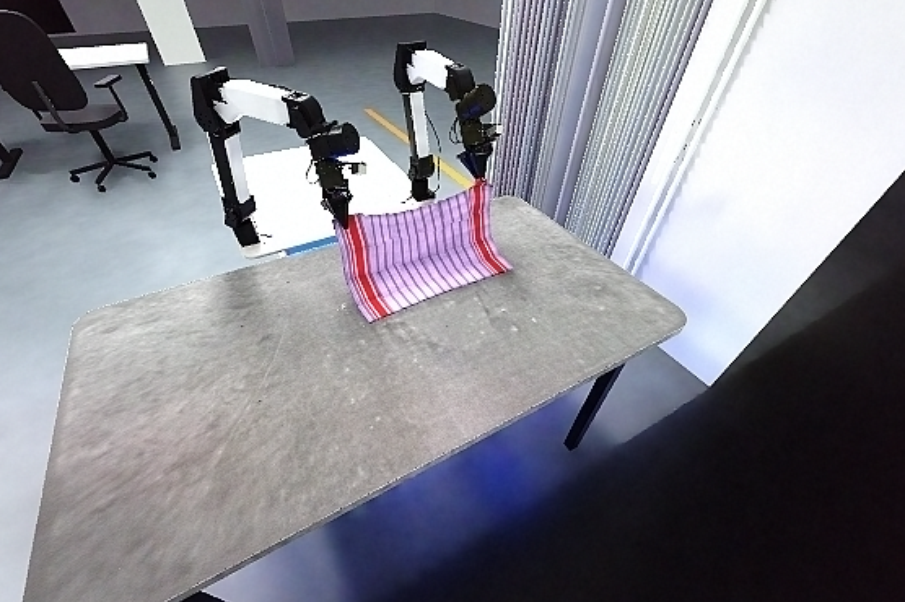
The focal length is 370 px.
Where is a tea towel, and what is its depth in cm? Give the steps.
Position in the image: (463, 243)
Edges: (412, 208), (436, 295)
Apparent span = sqrt((436 - 412)^2 + (295 - 208)^2) = 90 px
Physical span: about 24.4 cm
Depth = focal length * physical span / apparent span = 370 * 24.4 / 90 = 100.3 cm
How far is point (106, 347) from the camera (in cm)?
86.8
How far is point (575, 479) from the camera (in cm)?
140.9
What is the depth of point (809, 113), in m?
1.12
